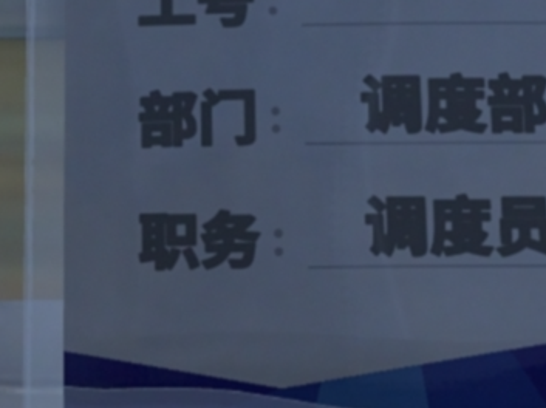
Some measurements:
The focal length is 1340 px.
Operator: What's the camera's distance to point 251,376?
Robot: 0.136 m
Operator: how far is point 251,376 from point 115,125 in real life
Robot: 0.030 m
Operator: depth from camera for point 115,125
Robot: 0.141 m
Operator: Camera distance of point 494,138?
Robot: 0.143 m
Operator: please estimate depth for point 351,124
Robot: 0.141 m
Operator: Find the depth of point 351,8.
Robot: 0.144 m
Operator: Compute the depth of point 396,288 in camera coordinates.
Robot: 0.138 m
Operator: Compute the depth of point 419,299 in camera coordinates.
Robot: 0.138 m
